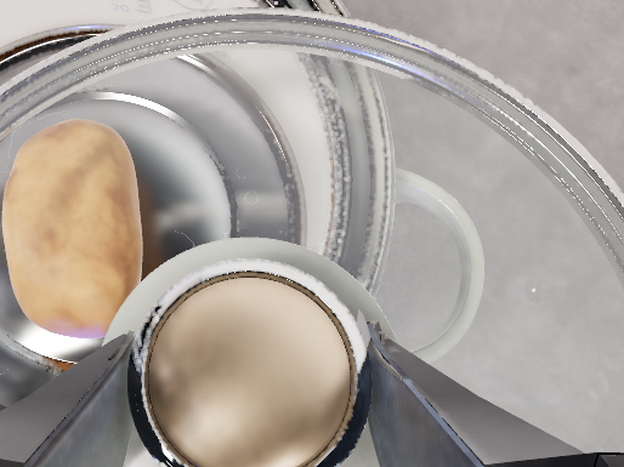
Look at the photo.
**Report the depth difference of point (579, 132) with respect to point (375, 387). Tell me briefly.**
Point (579, 132) is more remote from the camera than point (375, 387) by 25.4 centimetres.

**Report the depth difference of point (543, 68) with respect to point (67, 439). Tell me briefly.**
Point (543, 68) is more remote from the camera than point (67, 439) by 29.5 centimetres.

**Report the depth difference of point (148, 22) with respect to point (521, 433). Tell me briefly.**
Point (148, 22) is more remote from the camera than point (521, 433) by 10.1 centimetres.

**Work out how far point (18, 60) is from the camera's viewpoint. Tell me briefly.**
The range from the camera to point (18, 60) is 29.7 centimetres.

